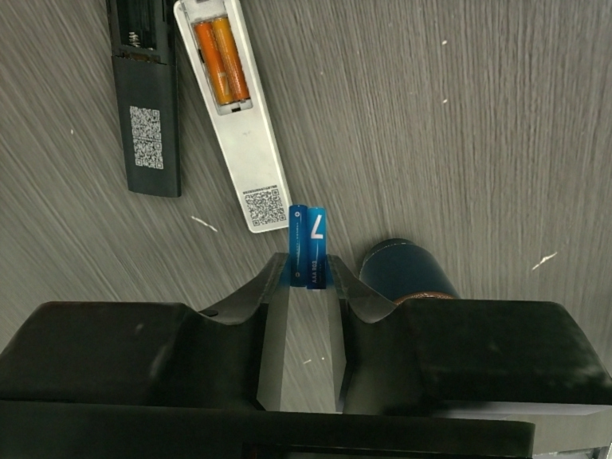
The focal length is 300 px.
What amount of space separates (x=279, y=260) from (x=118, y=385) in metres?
0.101

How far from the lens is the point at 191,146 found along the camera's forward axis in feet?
0.733

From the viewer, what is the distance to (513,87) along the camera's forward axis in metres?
0.200

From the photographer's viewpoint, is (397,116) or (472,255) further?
(472,255)

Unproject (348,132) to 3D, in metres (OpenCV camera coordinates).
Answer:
(0.031, -0.070, 0.216)

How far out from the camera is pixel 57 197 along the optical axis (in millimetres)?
245

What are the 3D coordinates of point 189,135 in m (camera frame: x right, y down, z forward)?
(-0.086, -0.069, 0.220)

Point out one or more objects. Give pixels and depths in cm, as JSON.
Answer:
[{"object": "white remote control", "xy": [256, 147], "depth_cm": 20.1}, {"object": "black remote control", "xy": [151, 114], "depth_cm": 19.9}, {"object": "blue battery", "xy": [300, 253], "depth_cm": 15.4}]

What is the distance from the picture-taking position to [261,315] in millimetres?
84

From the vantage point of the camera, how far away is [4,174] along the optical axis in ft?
0.779

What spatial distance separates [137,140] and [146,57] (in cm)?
5.3

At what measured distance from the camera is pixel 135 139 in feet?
0.681

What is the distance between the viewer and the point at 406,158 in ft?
0.734

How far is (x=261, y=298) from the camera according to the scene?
0.299 ft

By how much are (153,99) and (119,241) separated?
133 millimetres

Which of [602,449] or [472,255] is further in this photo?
[602,449]

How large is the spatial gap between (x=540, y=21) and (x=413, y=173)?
0.114 metres

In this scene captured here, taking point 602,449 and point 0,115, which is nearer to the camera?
point 0,115
